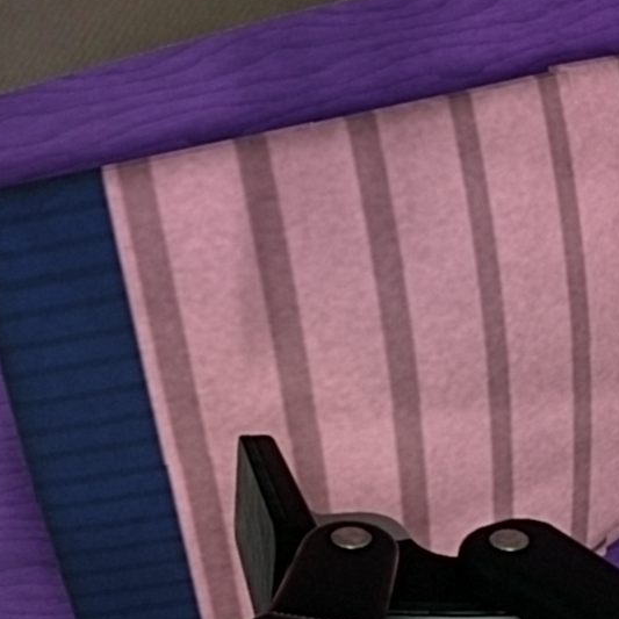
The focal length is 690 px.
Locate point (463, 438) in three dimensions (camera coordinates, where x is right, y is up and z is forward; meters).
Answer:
(0.041, -0.034, 0.176)

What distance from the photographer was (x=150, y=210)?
5.65 inches

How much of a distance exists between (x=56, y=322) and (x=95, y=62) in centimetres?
12.6

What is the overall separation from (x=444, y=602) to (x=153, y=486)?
0.098 m

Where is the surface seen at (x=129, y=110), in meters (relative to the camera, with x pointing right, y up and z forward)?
(-0.040, 0.044, 0.145)

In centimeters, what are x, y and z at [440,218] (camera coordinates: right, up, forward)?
(3.1, 2.0, 16.0)

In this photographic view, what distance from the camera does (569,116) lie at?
0.164m

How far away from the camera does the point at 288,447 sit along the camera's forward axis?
164 millimetres

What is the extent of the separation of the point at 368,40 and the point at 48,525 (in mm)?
140

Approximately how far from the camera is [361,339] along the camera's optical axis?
0.532 feet

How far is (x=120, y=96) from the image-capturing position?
0.473ft

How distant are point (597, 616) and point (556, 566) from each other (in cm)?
1.0

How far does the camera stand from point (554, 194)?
167 millimetres

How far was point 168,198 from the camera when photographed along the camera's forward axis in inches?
5.67

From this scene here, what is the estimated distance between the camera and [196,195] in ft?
0.476

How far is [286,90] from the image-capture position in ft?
0.502
